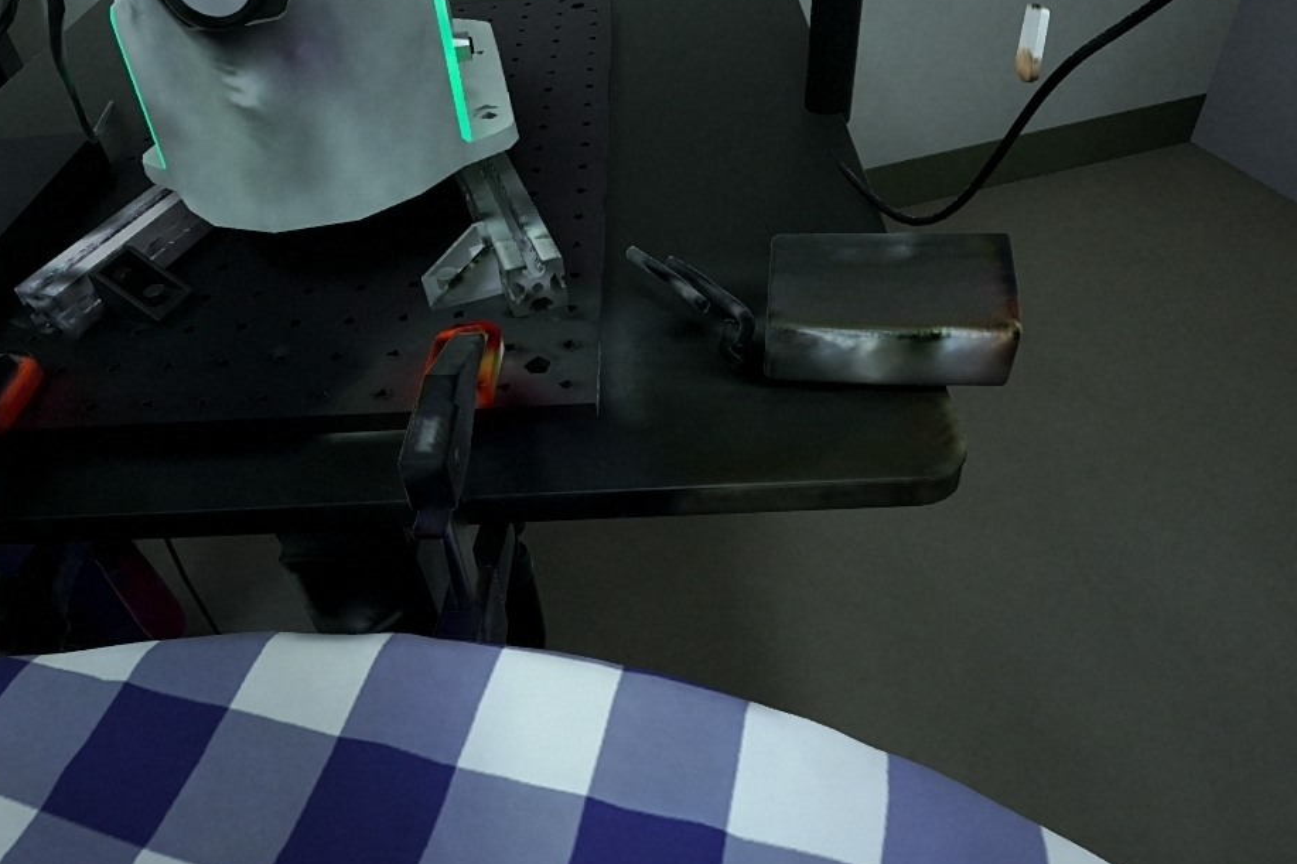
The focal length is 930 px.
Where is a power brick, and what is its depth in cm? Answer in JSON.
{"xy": [835, 308], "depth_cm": 35.5}
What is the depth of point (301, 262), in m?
0.460
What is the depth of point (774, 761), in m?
0.269
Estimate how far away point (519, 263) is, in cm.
39.4
